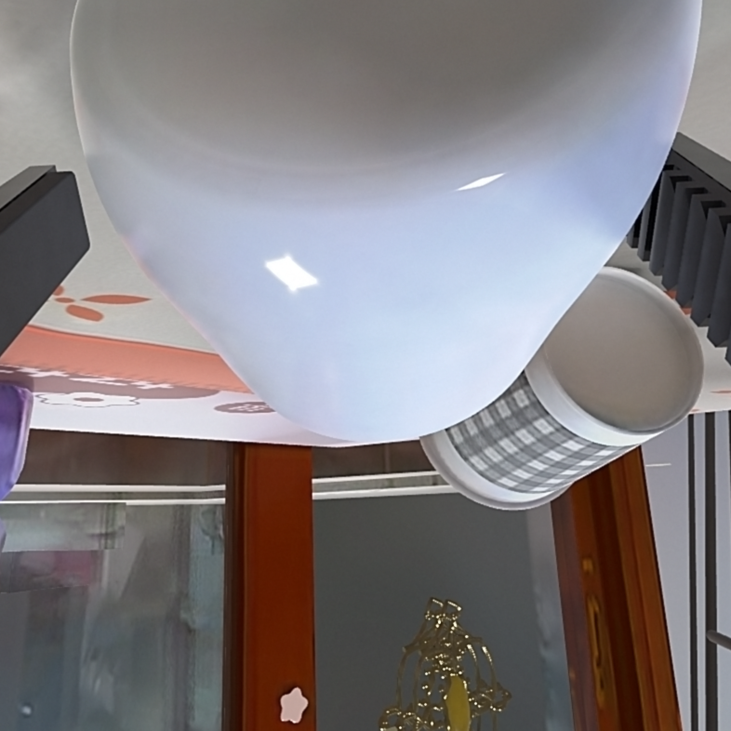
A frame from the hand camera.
Prompt: Which way must you shift to be aligned with point (x=653, y=411): left or right?
Response: right

Prompt: How big is the gap between the gripper tips and point (x=566, y=442) (millimetres)?
Response: 155

Prompt: How far in the gripper's pointing direction does point (x=653, y=411) lie beyond the fingertips (millimetres)?
Response: 90

